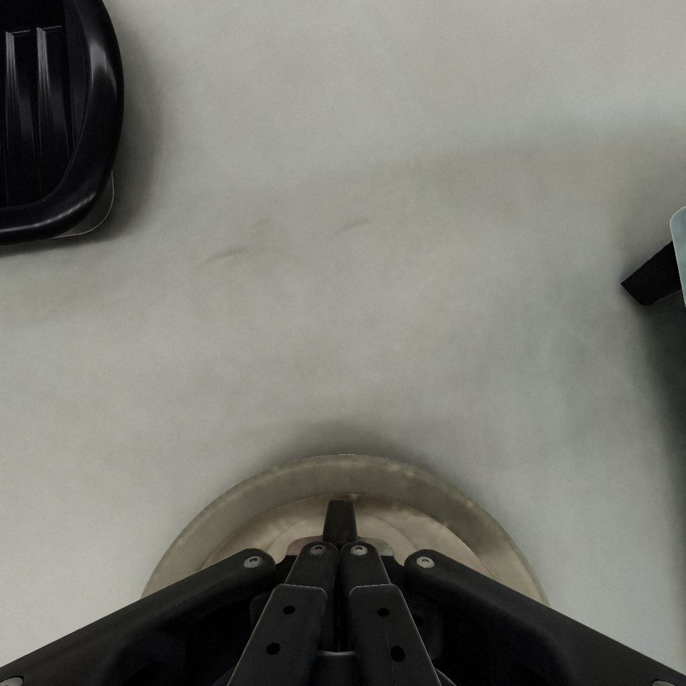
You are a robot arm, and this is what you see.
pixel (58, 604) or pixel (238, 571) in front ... Pixel (238, 571).
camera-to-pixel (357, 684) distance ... 5.4 cm.
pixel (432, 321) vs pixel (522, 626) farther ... Pixel (432, 321).
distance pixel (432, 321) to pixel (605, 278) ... 9.5 cm.
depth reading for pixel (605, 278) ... 16.2 cm.
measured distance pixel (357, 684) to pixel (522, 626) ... 3.6 cm.
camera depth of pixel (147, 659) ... 6.2 cm.
